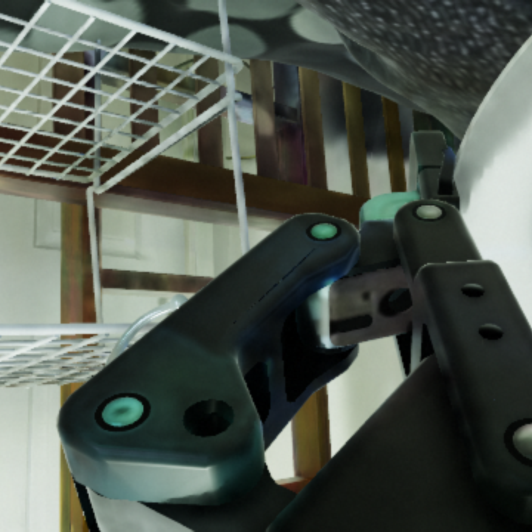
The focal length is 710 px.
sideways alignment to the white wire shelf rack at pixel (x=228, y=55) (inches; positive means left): 4.3
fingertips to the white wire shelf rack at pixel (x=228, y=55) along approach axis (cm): 33.5
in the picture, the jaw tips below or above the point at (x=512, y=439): above
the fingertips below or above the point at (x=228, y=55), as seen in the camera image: below
